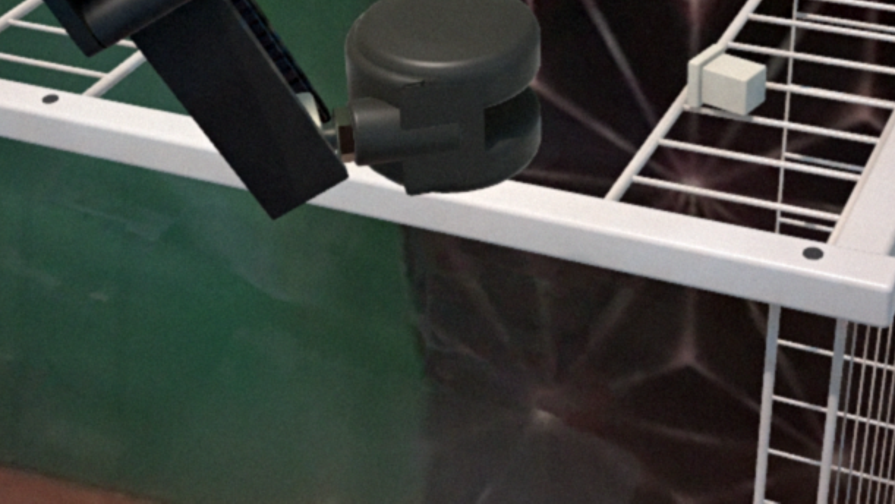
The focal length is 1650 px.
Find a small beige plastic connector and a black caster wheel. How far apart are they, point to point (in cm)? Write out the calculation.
Small beige plastic connector: at (712, 72), depth ≈ 60.4 cm
Black caster wheel: at (440, 136), depth ≈ 42.7 cm
Offset across the image ≈ 10.6 cm
Depth offset = 60.4 - 42.7 = 17.7 cm
Total distance = √(offset across the image² + depth offset²) = √(10.6² + 17.7²) = 20.6 cm
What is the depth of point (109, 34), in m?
0.355
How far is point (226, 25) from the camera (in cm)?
38.5
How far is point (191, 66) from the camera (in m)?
0.389
